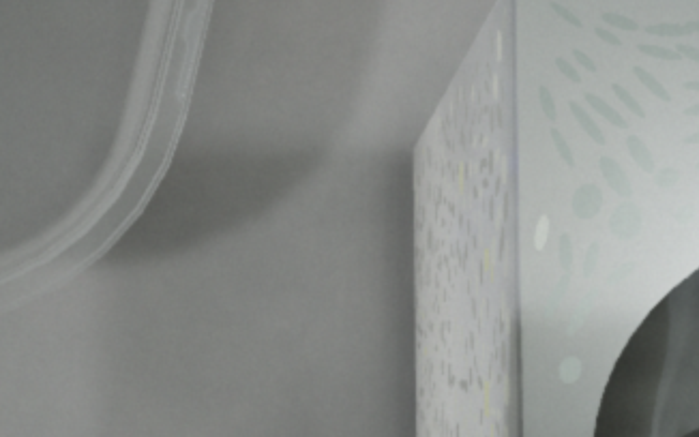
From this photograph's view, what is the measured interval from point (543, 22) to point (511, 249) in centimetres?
2.6

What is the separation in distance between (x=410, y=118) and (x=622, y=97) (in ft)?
0.436

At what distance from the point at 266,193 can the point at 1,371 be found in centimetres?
5.8

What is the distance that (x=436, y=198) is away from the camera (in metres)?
0.270

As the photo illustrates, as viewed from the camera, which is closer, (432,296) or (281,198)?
(432,296)

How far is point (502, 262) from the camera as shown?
191 mm

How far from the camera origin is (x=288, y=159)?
12.33 inches

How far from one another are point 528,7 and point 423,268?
11.3 centimetres

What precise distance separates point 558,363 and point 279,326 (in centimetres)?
13.4

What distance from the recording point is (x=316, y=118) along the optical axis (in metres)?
0.314

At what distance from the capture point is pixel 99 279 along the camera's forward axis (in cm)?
30.9

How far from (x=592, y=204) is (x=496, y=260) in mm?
18

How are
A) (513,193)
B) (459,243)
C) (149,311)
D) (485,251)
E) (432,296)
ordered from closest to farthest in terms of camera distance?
1. (513,193)
2. (485,251)
3. (459,243)
4. (432,296)
5. (149,311)

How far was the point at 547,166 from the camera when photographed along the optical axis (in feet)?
0.599

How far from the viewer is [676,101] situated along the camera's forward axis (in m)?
0.184

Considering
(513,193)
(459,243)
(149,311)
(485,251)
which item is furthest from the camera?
(149,311)

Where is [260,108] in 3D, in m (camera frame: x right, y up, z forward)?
(-0.017, 0.021, 0.314)

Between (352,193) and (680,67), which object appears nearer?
(680,67)

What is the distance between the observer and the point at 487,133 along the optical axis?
0.204m

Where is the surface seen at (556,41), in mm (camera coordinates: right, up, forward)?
(23, 20, 184)

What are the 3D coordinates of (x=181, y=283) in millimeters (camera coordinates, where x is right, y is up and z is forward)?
(-31, -12, 309)

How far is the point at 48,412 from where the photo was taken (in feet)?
1.002
